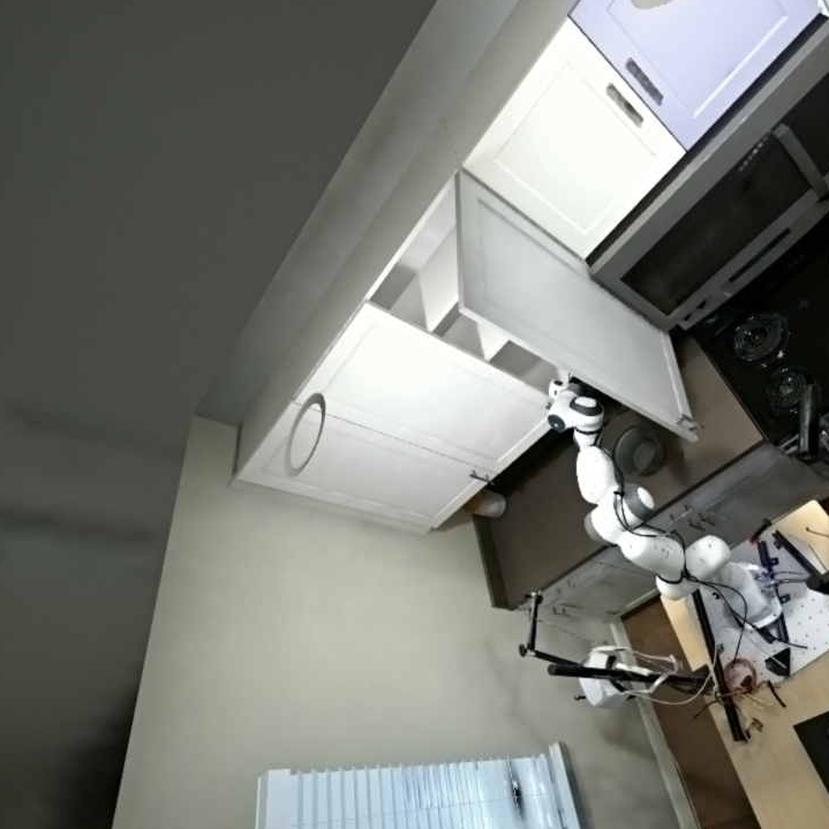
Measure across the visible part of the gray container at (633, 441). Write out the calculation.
Actual size ≈ 21.3 cm
Edges: (623, 430), (651, 472)
Size in pixels = sqrt((651 - 623)^2 + (472 - 430)^2) = 50 px
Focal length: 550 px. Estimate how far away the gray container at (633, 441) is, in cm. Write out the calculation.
Distance = focal length * actual size / size in pixels = 550 * 21.3 / 50 = 234.3 cm
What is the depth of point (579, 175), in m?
1.427
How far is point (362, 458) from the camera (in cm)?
209.3
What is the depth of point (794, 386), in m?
1.947
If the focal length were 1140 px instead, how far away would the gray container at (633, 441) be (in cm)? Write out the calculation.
Distance = focal length * actual size / size in pixels = 1140 * 21.3 / 50 = 485.6 cm
